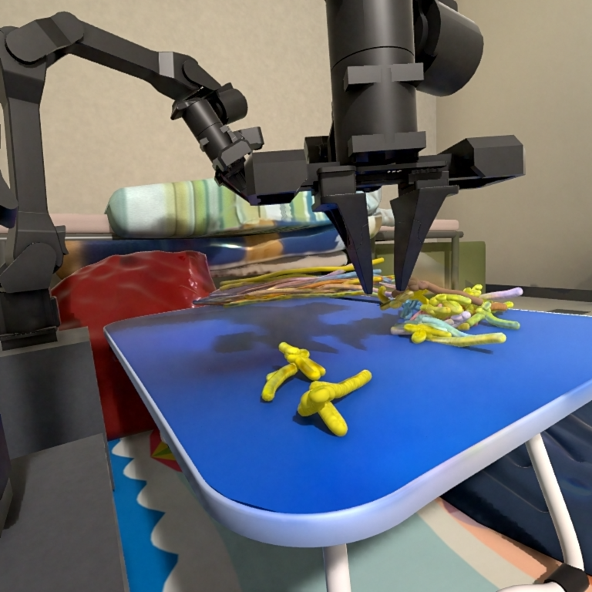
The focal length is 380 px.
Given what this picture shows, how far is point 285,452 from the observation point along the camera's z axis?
18.0 cm

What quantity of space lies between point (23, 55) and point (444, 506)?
30.60 inches

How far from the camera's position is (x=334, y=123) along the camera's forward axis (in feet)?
0.863

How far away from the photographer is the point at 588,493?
43.4 centimetres

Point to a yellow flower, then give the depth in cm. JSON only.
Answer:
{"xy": [445, 300], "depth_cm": 36.9}

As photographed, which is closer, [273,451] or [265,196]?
[273,451]

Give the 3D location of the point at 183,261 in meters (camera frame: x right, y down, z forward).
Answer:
(-0.292, -0.089, 0.983)

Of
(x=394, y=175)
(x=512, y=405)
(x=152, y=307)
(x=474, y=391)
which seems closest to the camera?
(x=512, y=405)

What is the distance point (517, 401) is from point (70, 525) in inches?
8.68

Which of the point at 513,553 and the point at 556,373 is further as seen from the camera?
the point at 513,553

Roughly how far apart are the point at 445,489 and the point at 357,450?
39 mm

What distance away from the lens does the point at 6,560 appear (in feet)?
0.430

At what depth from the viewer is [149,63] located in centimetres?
61.5

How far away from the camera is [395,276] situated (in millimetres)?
283

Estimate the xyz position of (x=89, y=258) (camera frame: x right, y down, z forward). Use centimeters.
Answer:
(-54.0, -9.8, 98.8)

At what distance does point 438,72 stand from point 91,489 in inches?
13.54

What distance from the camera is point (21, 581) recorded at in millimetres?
122

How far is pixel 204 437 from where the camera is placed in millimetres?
202
